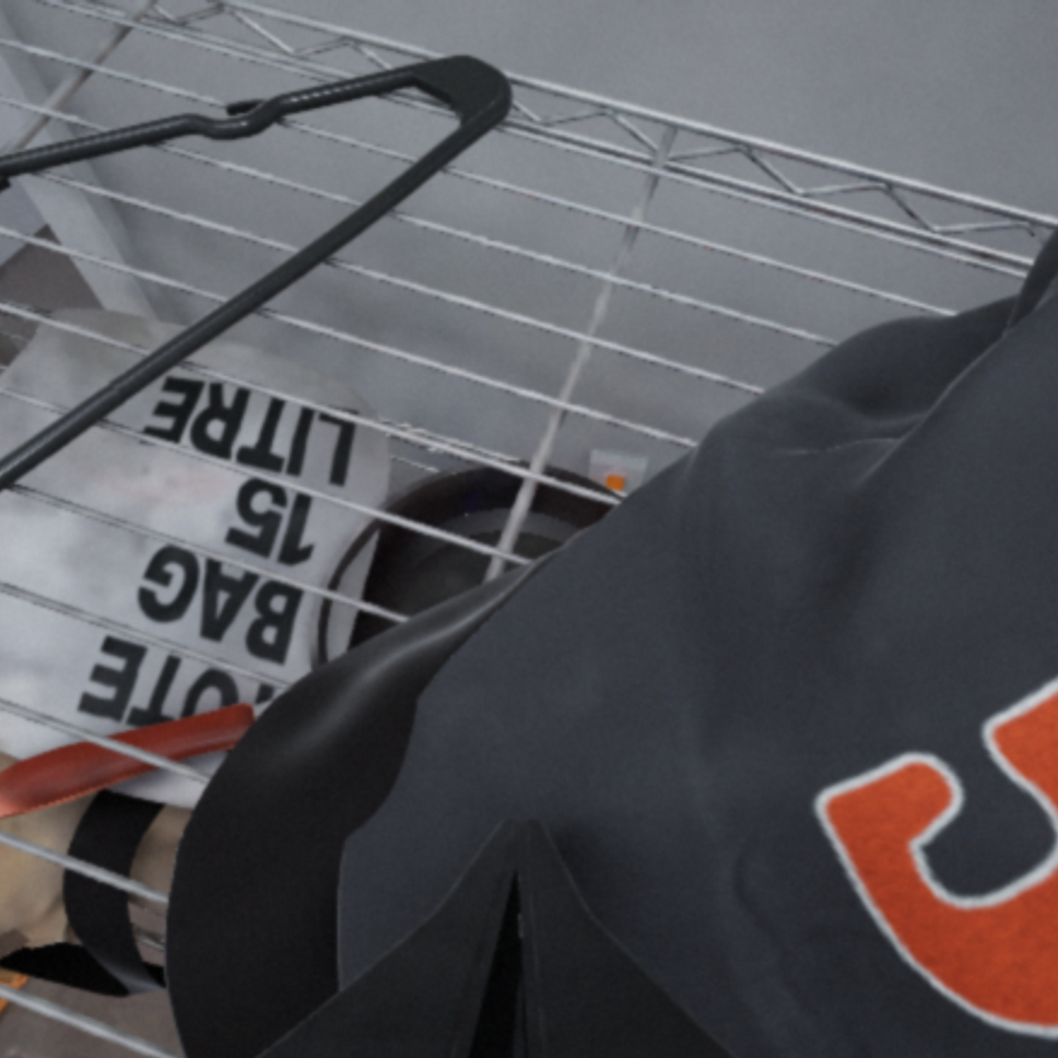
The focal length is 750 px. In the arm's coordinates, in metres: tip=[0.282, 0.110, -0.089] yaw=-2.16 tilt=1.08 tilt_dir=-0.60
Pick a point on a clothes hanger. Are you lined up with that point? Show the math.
Clothes hanger: pixel (463, 83)
Spot straight below the gripper: (519, 843)
Error right in the image ≈ -0.026 m
Error up in the image ≈ 0.299 m
Image right, in the arm's axes = (cos(yaw), sin(yaw)) = (cos(-2.16), sin(-2.16)) = (-0.556, -0.831)
Image up, in the arm's axes = (-sin(yaw), cos(yaw)) = (0.831, -0.556)
Move = error right · image right + error up · image up = -0.026 · (-0.556, -0.831) + 0.299 · (0.831, -0.556) = (0.263, -0.145) m
New position = tip + move = (0.282, 0.110) + (0.263, -0.145) = (0.545, -0.035) m
Length of the move = √(0.263² + (-0.145)²) = 0.300 m
Lined up (within 0.02 m)? 0.300 ≥ 0.02, so no
